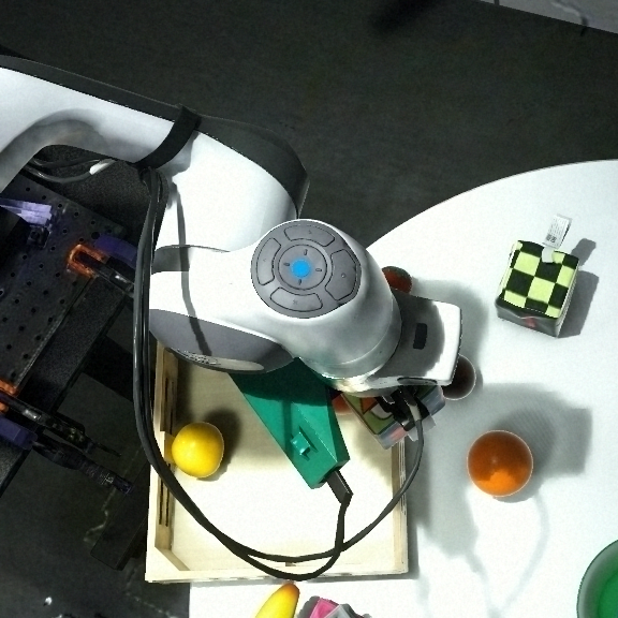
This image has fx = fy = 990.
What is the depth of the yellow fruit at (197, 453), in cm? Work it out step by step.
Real span ≈ 6.2 cm
Endpoints: (197, 421), (197, 477)
Span in pixels = 477 - 421 = 56 px
Distance = focal length × real span / span in pixels = 990 × 6.2 / 56 = 109.6 cm
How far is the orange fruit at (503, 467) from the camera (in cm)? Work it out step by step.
Real span ≈ 7.1 cm
Endpoints: (475, 439), (522, 487)
Span in pixels = √((522 - 475)² + (487 - 439)²) = 67 px
Distance = focal length × real span / span in pixels = 990 × 7.1 / 67 = 104.9 cm
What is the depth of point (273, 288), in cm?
64.3
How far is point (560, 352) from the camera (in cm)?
115.2
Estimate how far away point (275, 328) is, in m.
0.665
